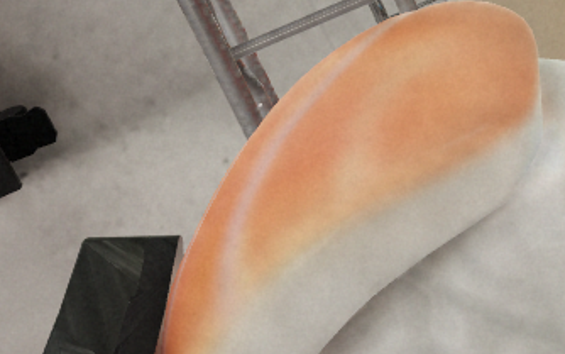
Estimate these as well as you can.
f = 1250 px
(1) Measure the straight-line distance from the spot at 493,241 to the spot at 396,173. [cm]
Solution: Best guess: 0.7 cm.
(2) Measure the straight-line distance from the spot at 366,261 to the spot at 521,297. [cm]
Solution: Best guess: 0.9 cm.
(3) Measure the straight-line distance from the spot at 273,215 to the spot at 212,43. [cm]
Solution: Best guess: 22.0 cm.
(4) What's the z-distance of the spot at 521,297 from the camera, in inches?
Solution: Close to 2.8 in.
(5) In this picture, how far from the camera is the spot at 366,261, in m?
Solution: The camera is 0.071 m from the spot at 366,261.
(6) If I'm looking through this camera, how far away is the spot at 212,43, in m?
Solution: 0.289 m, roughly.
